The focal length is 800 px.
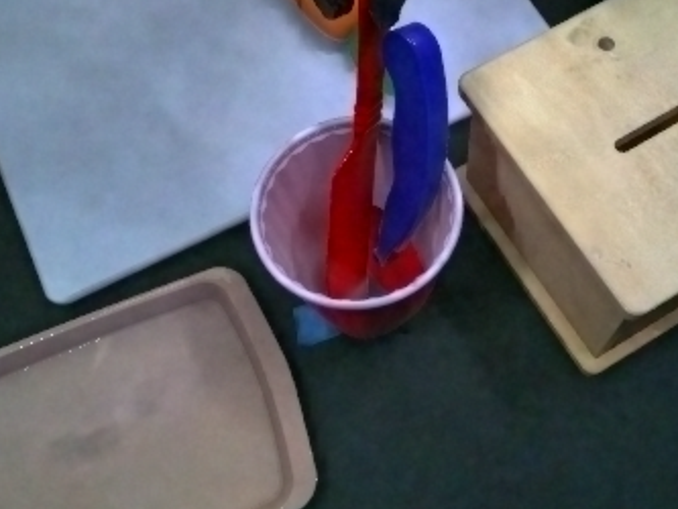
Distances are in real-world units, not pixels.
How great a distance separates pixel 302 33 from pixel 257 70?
1.59 inches

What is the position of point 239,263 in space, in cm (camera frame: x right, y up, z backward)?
(-5.9, -0.6, -49.4)

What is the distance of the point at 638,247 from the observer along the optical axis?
355 millimetres

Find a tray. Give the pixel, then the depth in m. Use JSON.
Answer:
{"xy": [159, 375], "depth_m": 0.470}

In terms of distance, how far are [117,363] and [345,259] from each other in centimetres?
15.3

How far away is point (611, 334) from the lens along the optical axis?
396 mm

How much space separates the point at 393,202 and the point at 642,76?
0.458 feet

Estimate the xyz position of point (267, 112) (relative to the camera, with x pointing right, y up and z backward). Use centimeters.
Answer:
(-4.5, 9.1, -52.5)

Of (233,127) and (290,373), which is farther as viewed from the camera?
(233,127)

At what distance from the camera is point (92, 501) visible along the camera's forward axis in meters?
0.446

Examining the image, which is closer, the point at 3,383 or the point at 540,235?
the point at 540,235

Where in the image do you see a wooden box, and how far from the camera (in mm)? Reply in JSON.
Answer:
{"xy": [603, 224], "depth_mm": 361}

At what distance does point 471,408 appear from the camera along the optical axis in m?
0.443

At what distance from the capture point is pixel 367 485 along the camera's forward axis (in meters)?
0.434

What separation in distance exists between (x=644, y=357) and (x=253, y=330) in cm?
22.3

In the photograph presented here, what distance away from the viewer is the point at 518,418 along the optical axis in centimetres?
43.8

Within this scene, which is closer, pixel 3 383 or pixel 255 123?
pixel 3 383

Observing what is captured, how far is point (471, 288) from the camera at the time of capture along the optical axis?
0.471 m

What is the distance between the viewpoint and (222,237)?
19.76 inches
